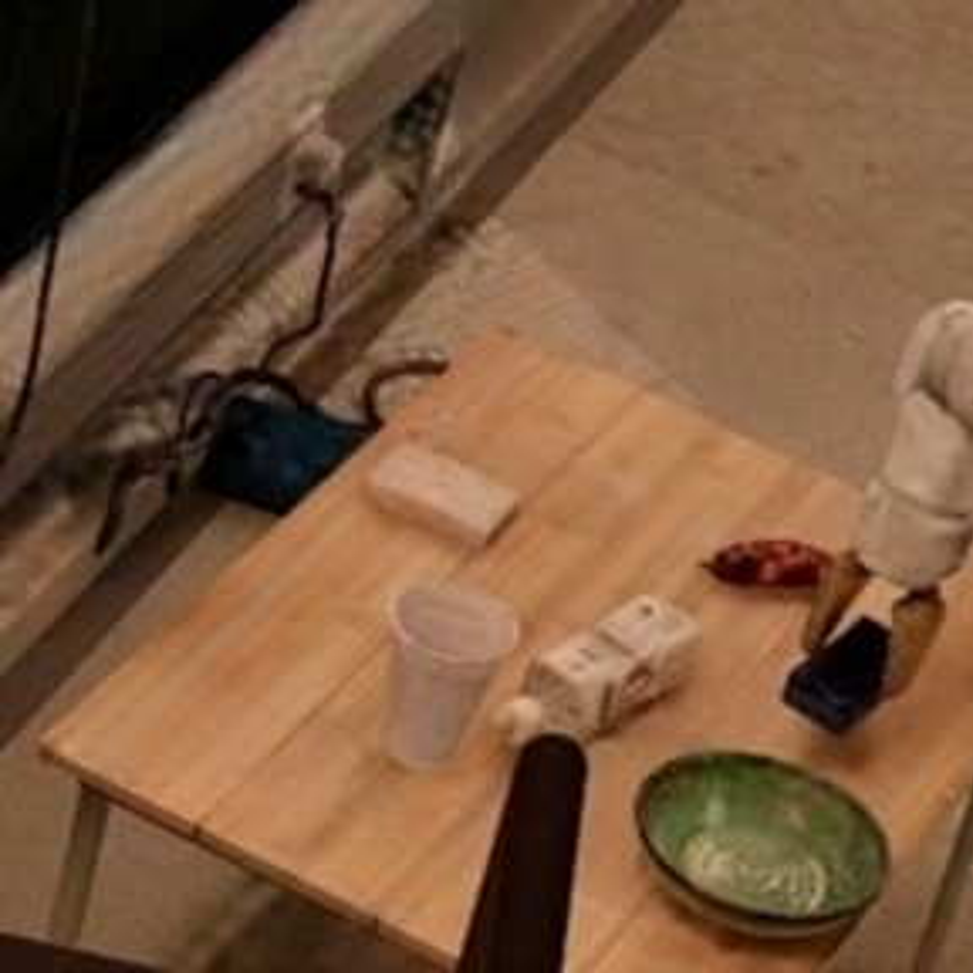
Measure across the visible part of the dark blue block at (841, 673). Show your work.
Physical size ≈ 6.5 cm
Edges: (821, 649), (871, 709)
Size in the image = √((871 − 821)² + (709 − 649)²) = 78 px
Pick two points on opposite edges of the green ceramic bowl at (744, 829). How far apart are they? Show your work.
Physical size ≈ 19.9 cm
Edges: (642, 784), (871, 899)
Size in the image = √((871 − 642)² + (899 − 784)²) = 256 px
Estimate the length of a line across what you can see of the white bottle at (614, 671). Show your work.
Physical size ≈ 7.2 cm
Edges: (589, 628), (634, 705)
Size in the image = √((634 − 589)² + (705 − 628)²) = 89 px
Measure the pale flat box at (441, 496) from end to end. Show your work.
Physical size ≈ 12.0 cm
Edges: (376, 466), (506, 526)
Size in the image = √((506 − 376)² + (526 − 466)²) = 143 px
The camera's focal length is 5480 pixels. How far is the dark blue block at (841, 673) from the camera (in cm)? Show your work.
Distance from the camera = focal length × physical size ÷ size in the image = 5480 × 6.5 ÷ 78 = 456.7 cm
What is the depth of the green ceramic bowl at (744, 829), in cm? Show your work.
Distance from the camera = focal length × physical size ÷ size in the image = 5480 × 19.9 ÷ 256 = 426.0 cm
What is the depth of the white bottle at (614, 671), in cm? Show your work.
Distance from the camera = focal length × physical size ÷ size in the image = 5480 × 7.2 ÷ 89 = 443.3 cm
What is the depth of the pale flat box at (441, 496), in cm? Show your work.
Distance from the camera = focal length × physical size ÷ size in the image = 5480 × 12.0 ÷ 143 = 459.9 cm
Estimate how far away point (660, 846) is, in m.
4.251
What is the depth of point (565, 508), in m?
4.622
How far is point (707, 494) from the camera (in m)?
4.696
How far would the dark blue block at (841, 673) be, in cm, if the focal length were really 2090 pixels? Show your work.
Distance from the camera = focal length × physical size ÷ size in the image = 2090 × 6.5 ÷ 78 = 174.2 cm
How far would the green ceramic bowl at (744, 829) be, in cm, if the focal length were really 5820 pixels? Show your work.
Distance from the camera = focal length × physical size ÷ size in the image = 5820 × 19.9 ÷ 256 = 452.4 cm
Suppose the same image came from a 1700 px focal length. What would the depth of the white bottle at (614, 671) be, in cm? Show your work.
Distance from the camera = focal length × physical size ÷ size in the image = 1700 × 7.2 ÷ 89 = 137.5 cm
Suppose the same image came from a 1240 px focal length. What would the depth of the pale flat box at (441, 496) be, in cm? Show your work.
Distance from the camera = focal length × physical size ÷ size in the image = 1240 × 12.0 ÷ 143 = 104.1 cm
